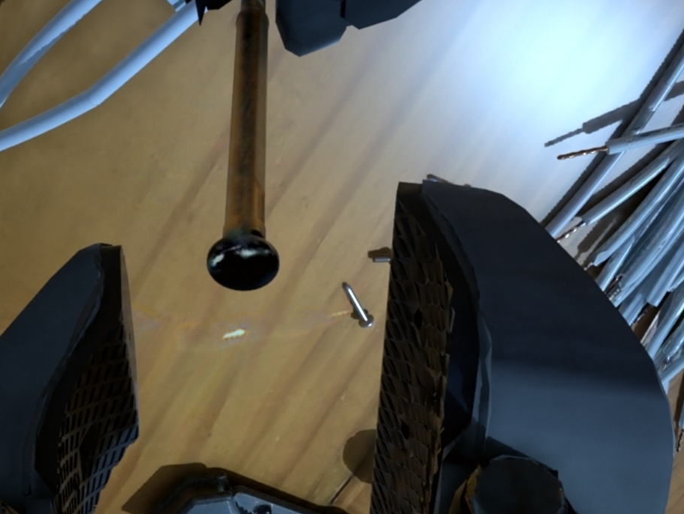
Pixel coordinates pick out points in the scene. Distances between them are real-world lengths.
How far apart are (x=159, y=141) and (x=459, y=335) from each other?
204 mm

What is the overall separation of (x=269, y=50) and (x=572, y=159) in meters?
0.111

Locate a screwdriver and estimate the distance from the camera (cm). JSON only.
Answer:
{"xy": [230, 265], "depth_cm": 13.1}

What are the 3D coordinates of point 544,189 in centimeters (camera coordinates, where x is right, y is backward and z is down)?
(6.6, -33.3, -2.2)

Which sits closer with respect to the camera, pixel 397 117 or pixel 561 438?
pixel 561 438

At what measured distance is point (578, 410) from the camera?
0.285ft

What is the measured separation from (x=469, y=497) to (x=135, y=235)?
8.94 inches

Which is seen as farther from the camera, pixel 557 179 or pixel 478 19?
pixel 557 179

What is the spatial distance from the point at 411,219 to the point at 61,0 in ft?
0.584

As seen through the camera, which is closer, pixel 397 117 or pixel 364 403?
pixel 397 117

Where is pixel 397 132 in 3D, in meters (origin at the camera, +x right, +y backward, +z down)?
(0.016, -0.302, -0.037)

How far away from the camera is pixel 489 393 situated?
8.6 cm

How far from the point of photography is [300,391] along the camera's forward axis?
0.353 metres

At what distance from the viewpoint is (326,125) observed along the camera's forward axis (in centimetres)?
29.3

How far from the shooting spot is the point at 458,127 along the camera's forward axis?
0.307 metres

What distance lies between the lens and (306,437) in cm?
36.7

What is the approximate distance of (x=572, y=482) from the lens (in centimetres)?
9.0

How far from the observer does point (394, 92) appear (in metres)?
0.293
